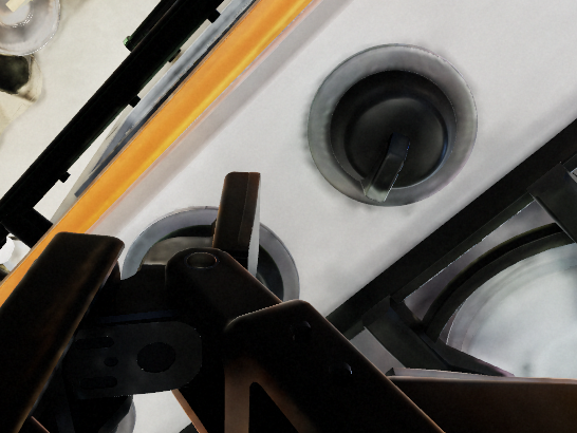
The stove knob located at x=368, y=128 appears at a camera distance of 21.1 centimeters.
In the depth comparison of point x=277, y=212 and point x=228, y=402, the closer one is point x=228, y=402.
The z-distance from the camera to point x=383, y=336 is 23.4 centimeters.
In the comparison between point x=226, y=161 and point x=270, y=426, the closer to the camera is point x=270, y=426.
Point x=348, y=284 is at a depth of 25.1 centimeters.
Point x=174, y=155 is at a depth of 23.5 centimeters.
